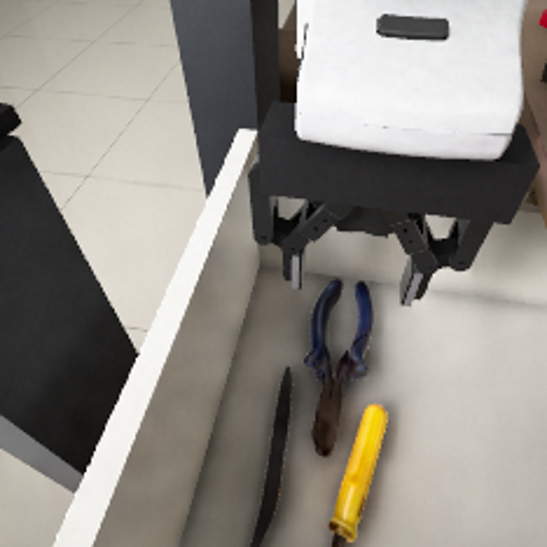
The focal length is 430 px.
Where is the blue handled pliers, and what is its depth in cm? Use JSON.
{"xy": [330, 412], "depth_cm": 32.8}
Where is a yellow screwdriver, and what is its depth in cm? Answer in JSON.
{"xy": [347, 508], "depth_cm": 28.6}
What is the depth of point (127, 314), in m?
1.266
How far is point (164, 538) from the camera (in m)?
0.255
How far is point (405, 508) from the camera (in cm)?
30.2
